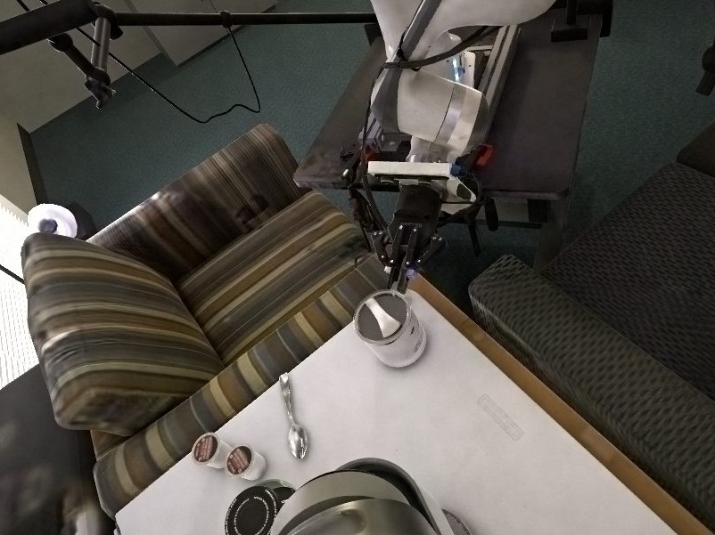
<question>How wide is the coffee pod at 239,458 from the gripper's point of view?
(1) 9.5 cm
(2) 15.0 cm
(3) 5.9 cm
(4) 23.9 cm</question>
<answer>3</answer>
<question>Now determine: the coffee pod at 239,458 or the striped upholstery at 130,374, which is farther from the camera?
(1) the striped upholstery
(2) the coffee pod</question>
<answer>1</answer>
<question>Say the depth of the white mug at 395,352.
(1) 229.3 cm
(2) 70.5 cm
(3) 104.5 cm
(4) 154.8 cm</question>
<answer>2</answer>
